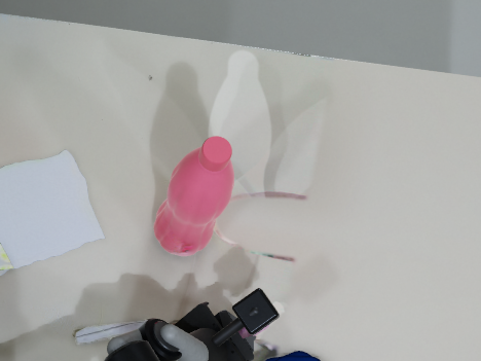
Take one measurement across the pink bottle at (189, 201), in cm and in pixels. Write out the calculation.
Physical span ≈ 7.0 cm
Edges: (167, 192), (220, 214)
Span in the image = √((220 − 167)² + (214 − 192)²) = 57 px
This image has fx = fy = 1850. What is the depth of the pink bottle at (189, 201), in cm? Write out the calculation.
Depth = focal length × physical span / span in the image = 1850 × 7.0 / 57 = 227.2 cm
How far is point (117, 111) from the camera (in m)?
2.447
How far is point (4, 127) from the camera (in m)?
2.401
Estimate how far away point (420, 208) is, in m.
2.506
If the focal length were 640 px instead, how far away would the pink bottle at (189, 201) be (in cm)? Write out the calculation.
Depth = focal length × physical span / span in the image = 640 × 7.0 / 57 = 78.6 cm
